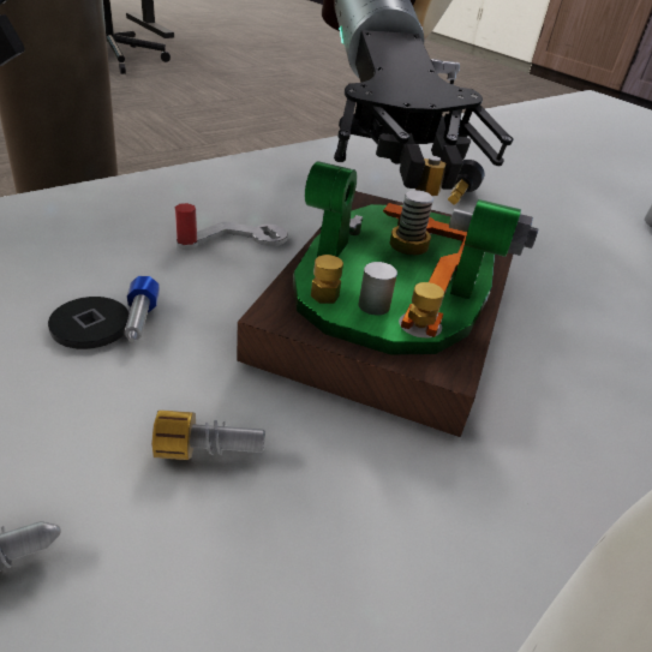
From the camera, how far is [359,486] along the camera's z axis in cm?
25.0

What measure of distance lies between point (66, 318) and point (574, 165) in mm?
497

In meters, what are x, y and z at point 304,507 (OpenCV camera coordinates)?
(-0.009, 0.075, 0.239)

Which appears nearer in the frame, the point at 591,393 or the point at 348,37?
the point at 591,393

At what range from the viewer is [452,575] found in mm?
221

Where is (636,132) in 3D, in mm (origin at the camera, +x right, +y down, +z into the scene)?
(354, -220, 692)

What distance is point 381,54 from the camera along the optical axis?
40.3 centimetres

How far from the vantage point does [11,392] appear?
0.272 meters

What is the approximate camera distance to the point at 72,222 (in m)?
0.404

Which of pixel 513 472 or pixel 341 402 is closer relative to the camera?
pixel 513 472

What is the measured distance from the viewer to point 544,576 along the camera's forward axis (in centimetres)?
22.6

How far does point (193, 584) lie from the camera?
0.207m

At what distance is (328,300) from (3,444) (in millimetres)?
162

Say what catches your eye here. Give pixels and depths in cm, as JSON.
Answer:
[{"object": "blue collar", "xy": [137, 299], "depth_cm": 31.9}, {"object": "gold hexagonal post", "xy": [430, 175], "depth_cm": 34.3}]

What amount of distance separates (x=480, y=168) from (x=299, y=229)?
17.2cm

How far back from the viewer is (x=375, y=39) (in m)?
0.416

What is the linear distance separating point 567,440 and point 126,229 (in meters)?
0.306

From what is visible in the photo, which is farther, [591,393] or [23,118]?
[23,118]
